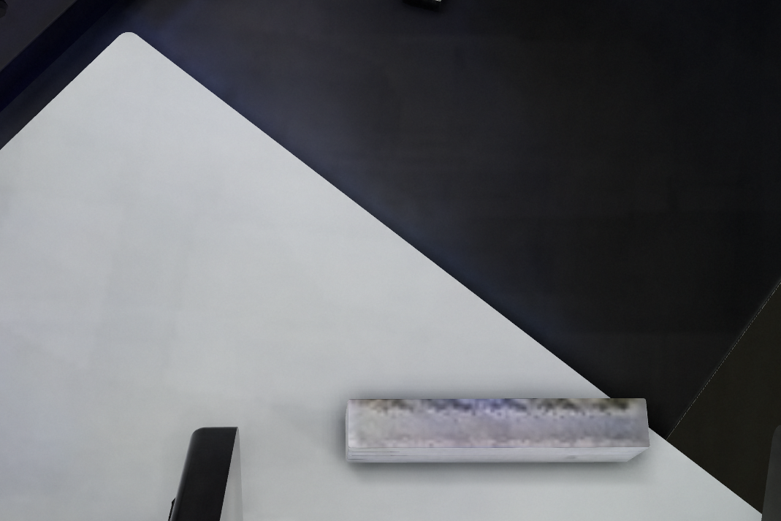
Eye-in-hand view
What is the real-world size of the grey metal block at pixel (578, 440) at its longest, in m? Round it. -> Maybe 0.06m.
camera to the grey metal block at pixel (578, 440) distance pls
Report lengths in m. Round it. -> That's 0.19m.
